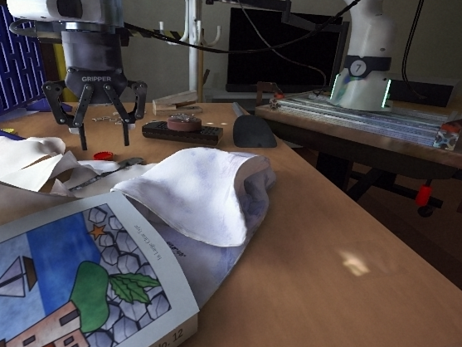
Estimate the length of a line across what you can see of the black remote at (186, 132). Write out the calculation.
Physical size ≈ 16.3 cm
Edges: (142, 128), (222, 137)
Apparent size = √((222 - 142)² + (137 - 128)²) = 81 px
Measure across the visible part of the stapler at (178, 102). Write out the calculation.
Physical size ≈ 11.9 cm
Edges: (153, 104), (195, 101)
Apparent size = √((195 - 153)² + (104 - 101)²) = 42 px
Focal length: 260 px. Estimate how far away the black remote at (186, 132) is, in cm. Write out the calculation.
Distance = focal length × physical size / apparent size = 260 × 16.3 / 81 = 52.3 cm
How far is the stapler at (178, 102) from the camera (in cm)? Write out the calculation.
Distance = focal length × physical size / apparent size = 260 × 11.9 / 42 = 73.7 cm
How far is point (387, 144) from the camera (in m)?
0.682
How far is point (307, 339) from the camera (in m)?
0.183
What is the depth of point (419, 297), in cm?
21.9
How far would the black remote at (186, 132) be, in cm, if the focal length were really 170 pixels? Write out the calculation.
Distance = focal length × physical size / apparent size = 170 × 16.3 / 81 = 34.2 cm
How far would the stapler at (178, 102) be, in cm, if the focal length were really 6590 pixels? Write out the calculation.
Distance = focal length × physical size / apparent size = 6590 × 11.9 / 42 = 1867.2 cm
